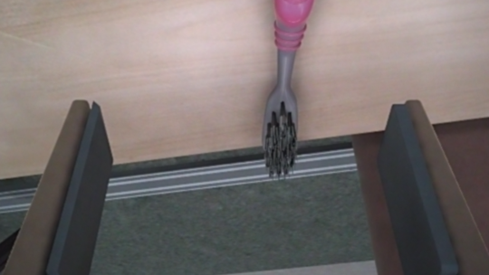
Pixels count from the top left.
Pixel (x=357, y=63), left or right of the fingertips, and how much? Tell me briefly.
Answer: Maybe 40 mm right.
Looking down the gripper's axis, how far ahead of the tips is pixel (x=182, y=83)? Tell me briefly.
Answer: Approx. 52 mm.
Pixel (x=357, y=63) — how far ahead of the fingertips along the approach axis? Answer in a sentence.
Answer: I'd say 52 mm.
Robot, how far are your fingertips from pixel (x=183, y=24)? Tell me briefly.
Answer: Looks like 55 mm.
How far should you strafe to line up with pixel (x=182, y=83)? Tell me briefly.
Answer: Just about 22 mm left.
